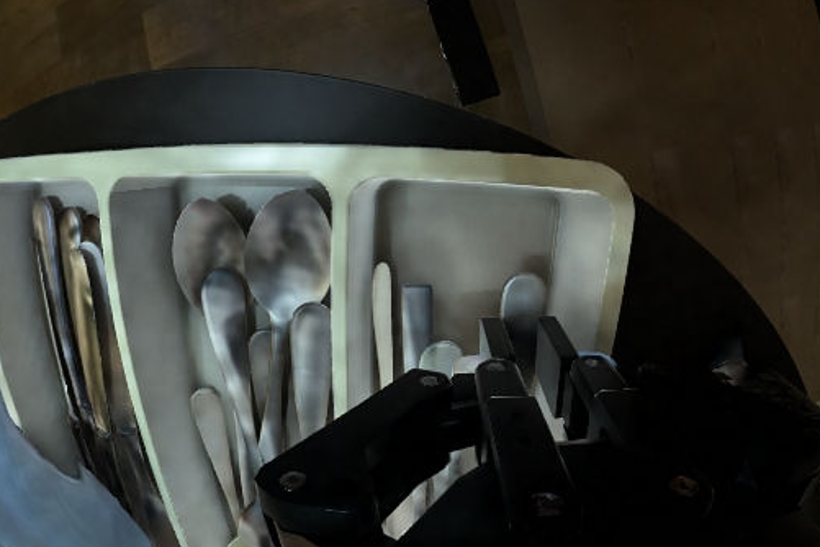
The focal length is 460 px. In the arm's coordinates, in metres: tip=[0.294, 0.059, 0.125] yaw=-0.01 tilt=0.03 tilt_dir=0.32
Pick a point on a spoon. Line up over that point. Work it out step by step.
Spoon: pixel (229, 328)
Spot straight below the gripper: (501, 310)
Gap right in the picture ≈ -0.118 m
Gap up in the picture ≈ -0.002 m
Picture right, in the arm's axes = (cos(yaw), sin(yaw)) = (cos(-0.01), sin(-0.01)) = (1.000, -0.010)
Picture up, in the arm's axes = (-sin(yaw), cos(yaw)) = (0.010, 1.000)
Move = gap right × picture right + gap up × picture up = -0.118 × (1.000, -0.010) + (-0.002) × (0.010, 1.000) = (-0.118, -0.001) m
Target = tip + move = (0.294, 0.059) + (-0.118, -0.001) = (0.176, 0.058) m
Length of the move = √((-0.118)² + (-0.001)²) = 0.118 m
Lined up before the move (within 0.02 m)? 0.118 ≥ 0.02, so no
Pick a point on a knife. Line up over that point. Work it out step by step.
Knife: pixel (82, 297)
Spot straight below the gripper: (501, 310)
Gap right in the picture ≈ -0.197 m
Gap up in the picture ≈ 0.013 m
Picture right, in the arm's axes = (cos(yaw), sin(yaw)) = (cos(-0.01), sin(-0.01)) = (1.000, -0.010)
Picture up, in the arm's axes = (-sin(yaw), cos(yaw)) = (0.010, 1.000)
Move = gap right × picture right + gap up × picture up = -0.197 × (1.000, -0.010) + 0.013 × (0.010, 1.000) = (-0.197, 0.015) m
Target = tip + move = (0.294, 0.059) + (-0.197, 0.015) = (0.097, 0.074) m
Length of the move = √((-0.197)² + 0.015²) = 0.198 m
Lined up before the move (within 0.02 m)? 0.198 ≥ 0.02, so no
